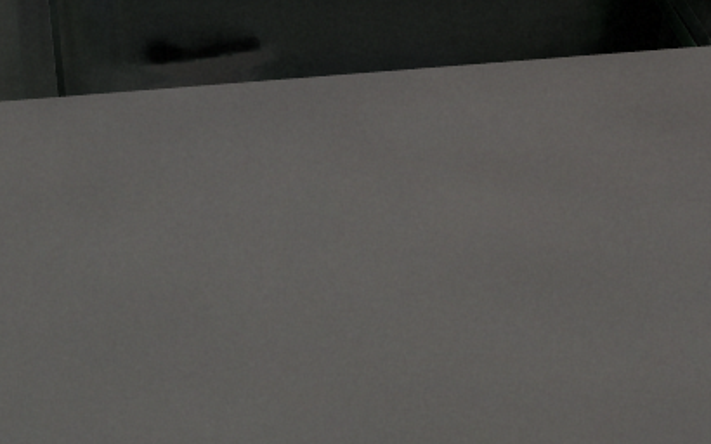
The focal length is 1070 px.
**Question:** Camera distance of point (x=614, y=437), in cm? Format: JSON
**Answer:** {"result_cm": 49.0}

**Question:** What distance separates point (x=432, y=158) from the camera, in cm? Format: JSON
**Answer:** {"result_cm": 77.7}

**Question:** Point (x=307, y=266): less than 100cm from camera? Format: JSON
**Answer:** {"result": true}

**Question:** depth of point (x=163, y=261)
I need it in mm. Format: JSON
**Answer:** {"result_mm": 629}

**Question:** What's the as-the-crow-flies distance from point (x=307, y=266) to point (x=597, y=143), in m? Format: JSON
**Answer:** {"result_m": 0.285}

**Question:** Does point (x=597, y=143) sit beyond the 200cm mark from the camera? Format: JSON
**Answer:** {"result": false}

